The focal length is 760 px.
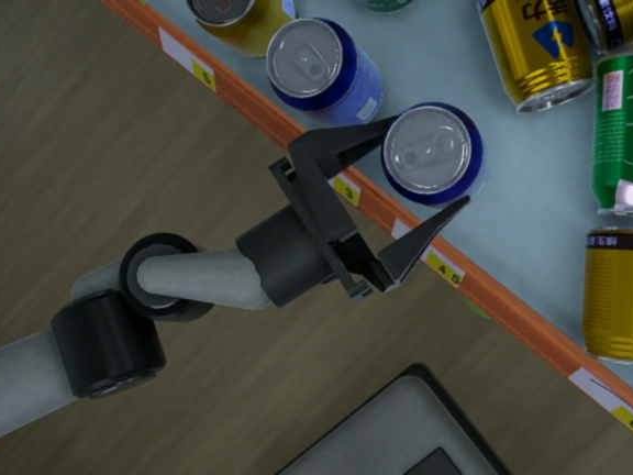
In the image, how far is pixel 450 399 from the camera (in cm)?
145.3

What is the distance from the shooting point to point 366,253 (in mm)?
524

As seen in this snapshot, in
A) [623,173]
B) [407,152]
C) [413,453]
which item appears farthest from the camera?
[413,453]

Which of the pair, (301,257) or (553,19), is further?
(553,19)

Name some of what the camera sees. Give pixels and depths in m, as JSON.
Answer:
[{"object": "gold can", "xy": [533, 50], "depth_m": 0.523}, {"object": "blue can", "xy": [429, 141], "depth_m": 0.468}]

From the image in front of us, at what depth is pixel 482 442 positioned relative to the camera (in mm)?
1430

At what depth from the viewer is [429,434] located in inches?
53.58

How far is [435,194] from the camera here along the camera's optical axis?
472 millimetres

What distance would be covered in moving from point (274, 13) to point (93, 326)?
0.880 ft

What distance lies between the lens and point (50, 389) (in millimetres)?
514

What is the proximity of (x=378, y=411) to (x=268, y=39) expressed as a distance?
3.064ft

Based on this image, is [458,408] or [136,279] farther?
[458,408]

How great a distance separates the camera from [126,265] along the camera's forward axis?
50.4 centimetres

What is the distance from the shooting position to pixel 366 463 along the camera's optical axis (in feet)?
4.571

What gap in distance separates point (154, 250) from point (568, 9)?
33.0 centimetres

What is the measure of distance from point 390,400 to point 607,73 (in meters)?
0.963

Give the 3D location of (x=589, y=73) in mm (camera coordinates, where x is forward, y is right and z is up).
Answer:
(529, 193, 116)

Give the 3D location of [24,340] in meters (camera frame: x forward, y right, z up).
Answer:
(0.530, -0.199, -0.070)
